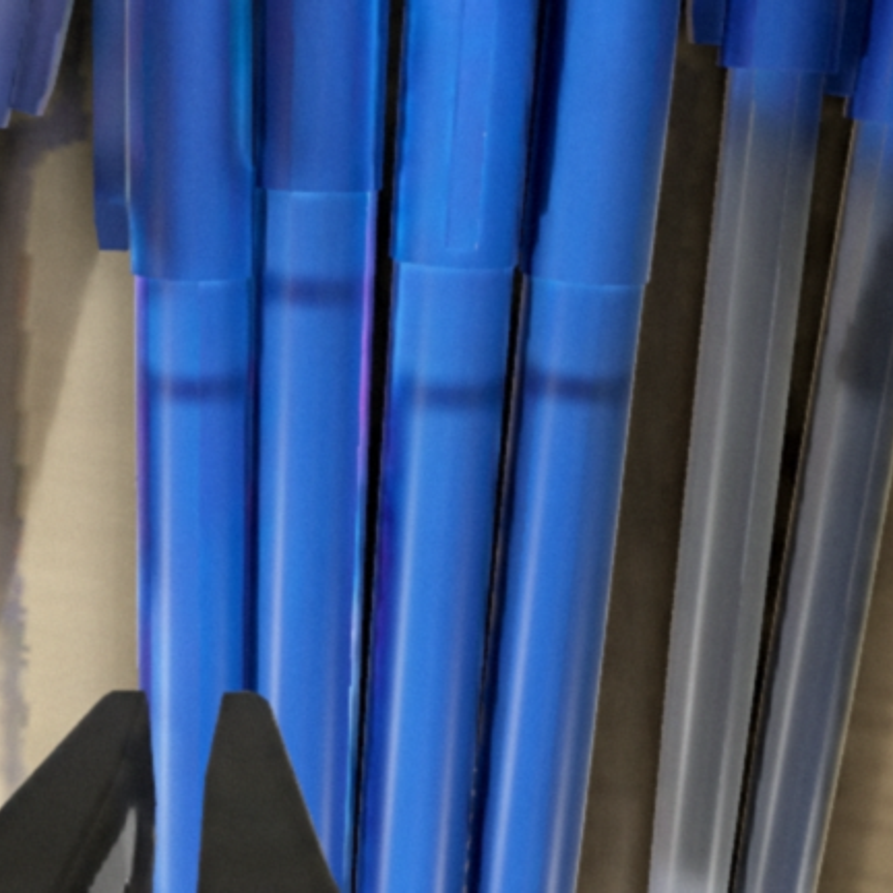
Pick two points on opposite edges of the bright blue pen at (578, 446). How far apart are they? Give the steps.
True size ≈ 1.2 cm
Opposite edges: (508, 441), (626, 450)
Size in the image = √((626 - 508)² + (450 - 441)²) = 118 px
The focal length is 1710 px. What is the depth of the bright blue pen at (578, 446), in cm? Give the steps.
Depth = focal length × true size / size in the image = 1710 × 1.2 / 118 = 17.4 cm
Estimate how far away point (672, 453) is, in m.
0.178
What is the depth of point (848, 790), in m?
0.188
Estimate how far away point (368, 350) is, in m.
0.167
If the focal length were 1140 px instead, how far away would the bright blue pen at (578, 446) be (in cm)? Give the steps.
Depth = focal length × true size / size in the image = 1140 × 1.2 / 118 = 11.6 cm
